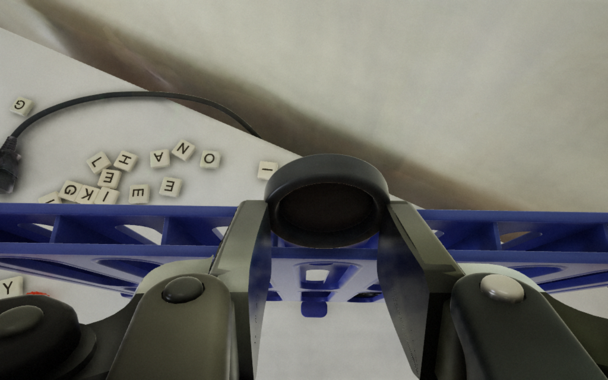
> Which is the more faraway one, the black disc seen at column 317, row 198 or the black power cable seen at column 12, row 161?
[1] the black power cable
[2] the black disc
1
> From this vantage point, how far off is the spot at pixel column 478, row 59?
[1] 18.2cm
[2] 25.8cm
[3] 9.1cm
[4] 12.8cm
2
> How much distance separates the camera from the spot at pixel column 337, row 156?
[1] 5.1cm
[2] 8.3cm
2
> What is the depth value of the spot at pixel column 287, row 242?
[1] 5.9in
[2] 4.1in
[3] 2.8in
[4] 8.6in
1
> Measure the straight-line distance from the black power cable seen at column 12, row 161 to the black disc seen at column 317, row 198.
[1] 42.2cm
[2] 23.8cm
1
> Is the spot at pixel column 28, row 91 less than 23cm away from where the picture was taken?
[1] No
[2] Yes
1
